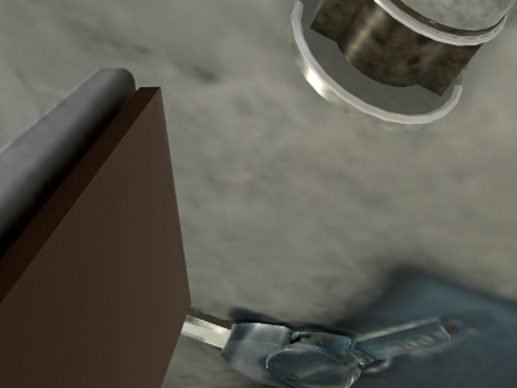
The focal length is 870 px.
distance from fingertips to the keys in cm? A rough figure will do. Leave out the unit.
14
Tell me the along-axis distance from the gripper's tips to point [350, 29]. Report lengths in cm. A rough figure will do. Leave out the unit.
4
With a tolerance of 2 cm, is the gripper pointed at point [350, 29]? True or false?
true
